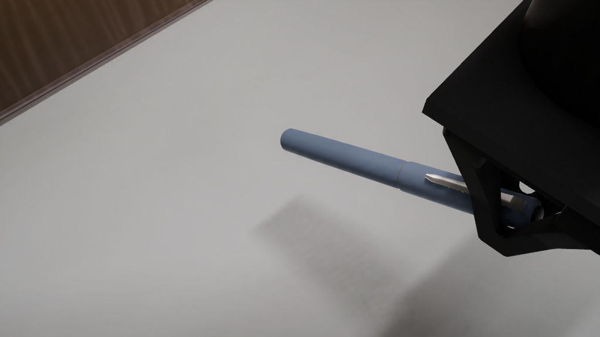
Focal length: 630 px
how far away is the blue pen @ (306, 144) from the camera in this shot
(a) 155 millimetres
(b) 76 millimetres
(c) 319 millimetres
=> (c) 319 millimetres
Where along the depth axis is the spot at pixel (62, 212), counting from the camera?
(a) 201 millimetres
(b) 799 millimetres
(c) 1593 millimetres
(d) 400 millimetres
=> (d) 400 millimetres
For the spot at pixel (530, 104) and the spot at pixel (463, 162), whose distance to the camera is larger?
(a) the spot at pixel (463, 162)
(b) the spot at pixel (530, 104)
=> (a) the spot at pixel (463, 162)
Estimate the camera's range to the spot at pixel (251, 121).
(a) 436 millimetres
(b) 1147 millimetres
(c) 707 millimetres
(d) 1862 millimetres
=> (a) 436 millimetres
Measure the straight-line distance from the spot at pixel (530, 104) to the blue pen @ (306, 144).
(a) 396 millimetres
(b) 159 millimetres
(c) 251 millimetres
=> (b) 159 millimetres
How much distance separates the camera from the spot at pixel (502, 111)?
(a) 246 millimetres
(b) 169 millimetres
=> (b) 169 millimetres
Which sits further from the lens, the spot at pixel (563, 102) or the spot at pixel (206, 277)?
(a) the spot at pixel (206, 277)
(b) the spot at pixel (563, 102)
=> (a) the spot at pixel (206, 277)
